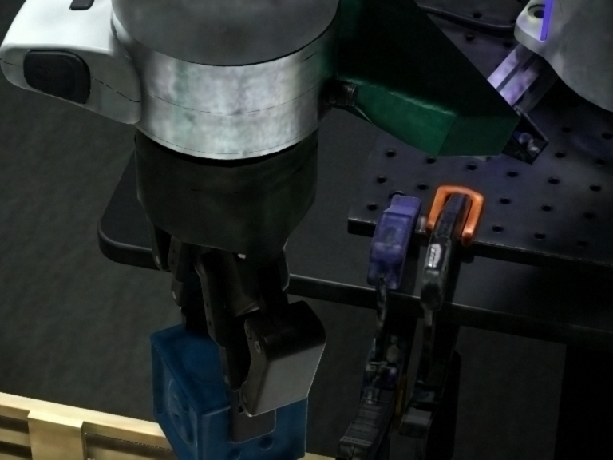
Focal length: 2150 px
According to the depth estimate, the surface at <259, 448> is 98 cm from the camera.
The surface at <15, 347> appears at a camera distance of 230 cm.
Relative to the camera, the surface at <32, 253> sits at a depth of 241 cm.
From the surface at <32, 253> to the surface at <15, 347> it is 15 cm.
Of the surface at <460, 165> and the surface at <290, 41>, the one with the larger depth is the surface at <460, 165>.
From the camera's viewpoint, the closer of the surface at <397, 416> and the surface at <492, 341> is the surface at <397, 416>.
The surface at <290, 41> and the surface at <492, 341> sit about 153 cm from each other.
